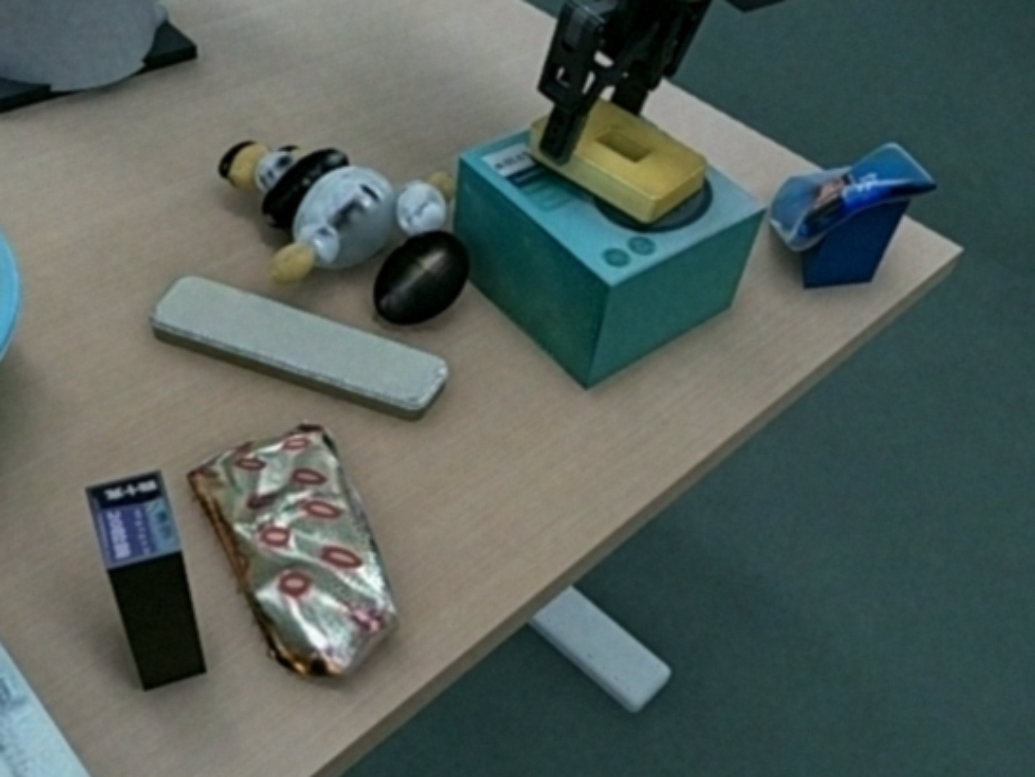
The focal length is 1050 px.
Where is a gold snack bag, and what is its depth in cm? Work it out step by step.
Pixel: (294, 535)
Edges: (239, 585), (369, 521)
Apparent size = √((369 − 239)² + (585 − 521)²) = 145 px
Actual size ≈ 7.5 cm
Distance = focal length × actual size ÷ apparent size = 1050 × 7.5 ÷ 145 = 54.3 cm
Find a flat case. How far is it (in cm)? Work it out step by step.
Pixel: (228, 334)
Edges: (156, 301), (439, 395)
Apparent size = √((439 − 156)² + (395 − 301)²) = 298 px
Actual size ≈ 18.8 cm
Distance = focal length × actual size ÷ apparent size = 1050 × 18.8 ÷ 298 = 66.2 cm
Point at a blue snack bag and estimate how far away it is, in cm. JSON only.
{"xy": [863, 213], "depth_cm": 75.7}
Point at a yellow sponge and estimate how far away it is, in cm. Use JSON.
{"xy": [641, 182], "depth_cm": 64.7}
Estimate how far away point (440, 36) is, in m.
0.960
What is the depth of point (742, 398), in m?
0.713
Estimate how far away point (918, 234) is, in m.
0.873
